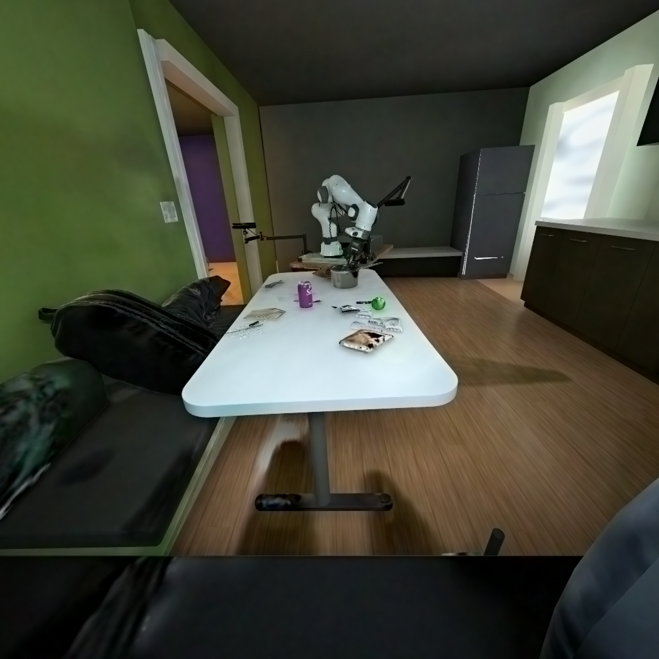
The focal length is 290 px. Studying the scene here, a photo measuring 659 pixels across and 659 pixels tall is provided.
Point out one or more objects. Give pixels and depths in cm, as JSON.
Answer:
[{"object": "crumpled snack bag", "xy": [369, 342], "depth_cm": 96.7}, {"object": "black backpack", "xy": [139, 334], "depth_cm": 101.5}, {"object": "silver pot", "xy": [347, 280], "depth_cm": 163.3}]

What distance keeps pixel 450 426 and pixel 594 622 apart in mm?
1470

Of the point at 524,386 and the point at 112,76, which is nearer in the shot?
the point at 112,76

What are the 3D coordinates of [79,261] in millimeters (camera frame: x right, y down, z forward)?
(-1025, -278, 1193)

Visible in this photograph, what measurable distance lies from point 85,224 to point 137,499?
1141 mm

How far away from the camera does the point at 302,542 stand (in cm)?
112.1

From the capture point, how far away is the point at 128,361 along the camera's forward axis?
1.025 metres

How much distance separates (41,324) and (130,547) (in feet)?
2.723

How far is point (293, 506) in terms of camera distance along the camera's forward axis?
122.1 centimetres

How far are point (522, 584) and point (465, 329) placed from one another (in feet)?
8.281

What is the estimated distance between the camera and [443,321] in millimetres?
3027

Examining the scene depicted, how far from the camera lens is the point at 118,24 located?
151.1cm

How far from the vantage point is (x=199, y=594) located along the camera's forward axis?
0.562 metres

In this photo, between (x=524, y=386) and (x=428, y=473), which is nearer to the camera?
(x=428, y=473)

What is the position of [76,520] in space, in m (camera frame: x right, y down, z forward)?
(-0.609, 0.460, 0.701)

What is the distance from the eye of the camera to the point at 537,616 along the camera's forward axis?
1.650 ft

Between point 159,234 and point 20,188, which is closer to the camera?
point 20,188

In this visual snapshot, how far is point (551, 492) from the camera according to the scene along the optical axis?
1259 millimetres
